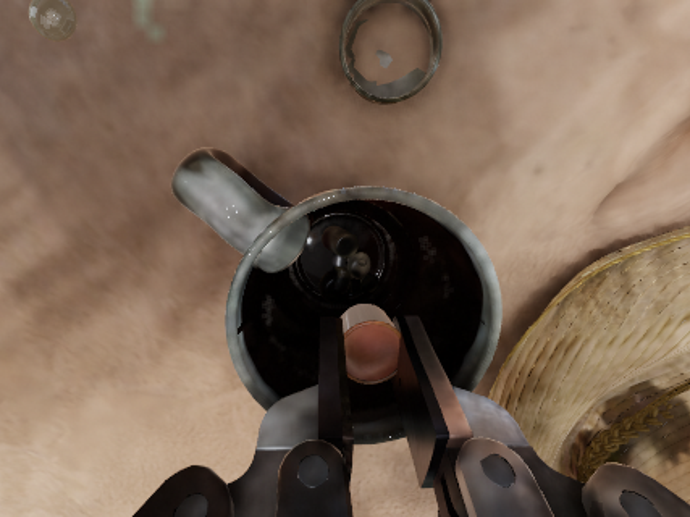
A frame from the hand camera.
(1) delta depth the surface at [21, 443] vs the glass gem at [41, 13]? (Unit: centimeters) Use a full sentence.
Solution: The depth gap between the glass gem at [41, 13] and the farther surface at [21, 443] is 5.4 centimeters.
(2) If you measured straight from the surface at [443, 290] to the small cap at [366, 330] with a ruler, what would you get? (Unit: centimeters) Use a full sentence.
Solution: A string stretched from the surface at [443, 290] to the small cap at [366, 330] would measure 3.9 centimeters.
(3) What's the z-distance of the surface at [151, 100] from the camera? (Unit: centimeters) Use a full sentence.
Solution: The range from the camera to the surface at [151, 100] is 13.4 centimeters.
(4) At what distance from the camera does the small cap at [366, 330] appear? (Unit: centimeters) Use a full sentence.
Solution: The estimated depth of the small cap at [366, 330] from the camera is 8.4 centimeters.
(5) What is the distance between the camera and the thin round ring at [406, 86]? (Unit: centimeters) Use a full sentence.
Solution: Relative to the camera, the thin round ring at [406, 86] sits at a depth of 14.6 centimeters.
